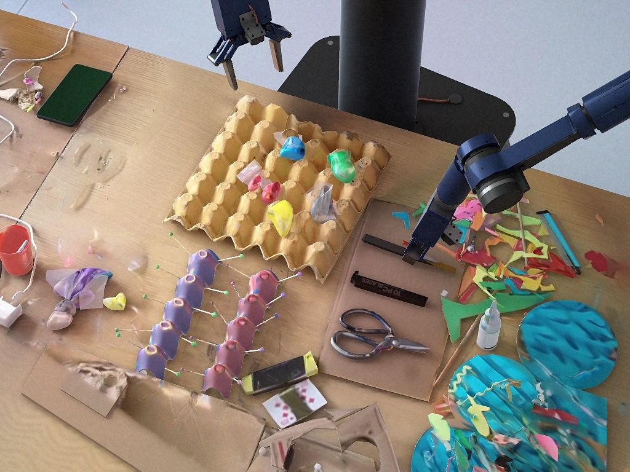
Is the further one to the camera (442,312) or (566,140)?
(442,312)

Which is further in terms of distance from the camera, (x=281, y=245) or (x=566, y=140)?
(x=281, y=245)

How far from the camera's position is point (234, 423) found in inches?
87.49

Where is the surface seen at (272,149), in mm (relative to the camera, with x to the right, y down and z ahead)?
(-75, -154, 2543)

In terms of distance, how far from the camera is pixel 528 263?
2.399 m

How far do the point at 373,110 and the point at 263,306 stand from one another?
0.624 metres

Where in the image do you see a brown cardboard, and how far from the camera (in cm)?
[373, 422], 217.6 cm

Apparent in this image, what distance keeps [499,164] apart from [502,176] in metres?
0.019

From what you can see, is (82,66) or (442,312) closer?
(442,312)

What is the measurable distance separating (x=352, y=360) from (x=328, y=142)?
443 mm

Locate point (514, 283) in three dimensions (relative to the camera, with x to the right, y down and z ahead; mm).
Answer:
(333, 78, 2382)

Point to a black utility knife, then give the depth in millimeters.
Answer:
(374, 240), 2408 millimeters

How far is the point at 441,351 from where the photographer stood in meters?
2.301

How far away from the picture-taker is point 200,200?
2465 mm

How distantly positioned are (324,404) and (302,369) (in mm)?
71

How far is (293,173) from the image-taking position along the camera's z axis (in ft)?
8.164

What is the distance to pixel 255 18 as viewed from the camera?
2.269m

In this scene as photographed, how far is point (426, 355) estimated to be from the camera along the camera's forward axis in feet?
7.533

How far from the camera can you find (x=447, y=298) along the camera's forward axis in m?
2.360

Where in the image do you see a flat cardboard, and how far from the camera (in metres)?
(151, 404), 2.241 metres
